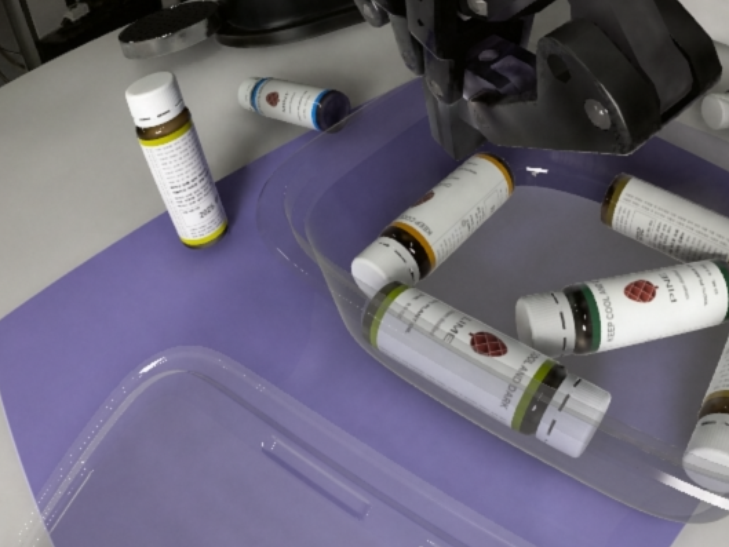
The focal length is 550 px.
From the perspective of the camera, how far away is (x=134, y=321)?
0.713 feet

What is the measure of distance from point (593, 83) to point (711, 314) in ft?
0.40

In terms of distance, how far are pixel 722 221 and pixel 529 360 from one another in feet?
0.33

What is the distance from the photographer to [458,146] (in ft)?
0.56

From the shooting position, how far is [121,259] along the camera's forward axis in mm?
247

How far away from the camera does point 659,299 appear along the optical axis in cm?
15.6

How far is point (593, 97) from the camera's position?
0.255 ft

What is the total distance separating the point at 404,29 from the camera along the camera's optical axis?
13.0 cm

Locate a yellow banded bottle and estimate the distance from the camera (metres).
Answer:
(179, 159), 0.208 metres

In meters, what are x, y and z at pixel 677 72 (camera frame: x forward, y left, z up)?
(0.075, -0.050, 0.033)

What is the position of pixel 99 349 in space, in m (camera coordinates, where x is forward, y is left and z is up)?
(0.209, 0.110, -0.031)

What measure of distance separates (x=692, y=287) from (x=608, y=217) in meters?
0.05

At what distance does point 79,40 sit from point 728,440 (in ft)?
5.88

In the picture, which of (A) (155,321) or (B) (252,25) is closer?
(A) (155,321)

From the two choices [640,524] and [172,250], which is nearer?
[640,524]

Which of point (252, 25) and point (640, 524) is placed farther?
point (252, 25)

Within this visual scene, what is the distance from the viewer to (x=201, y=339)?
0.21 metres

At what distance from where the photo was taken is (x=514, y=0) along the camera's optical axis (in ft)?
0.28
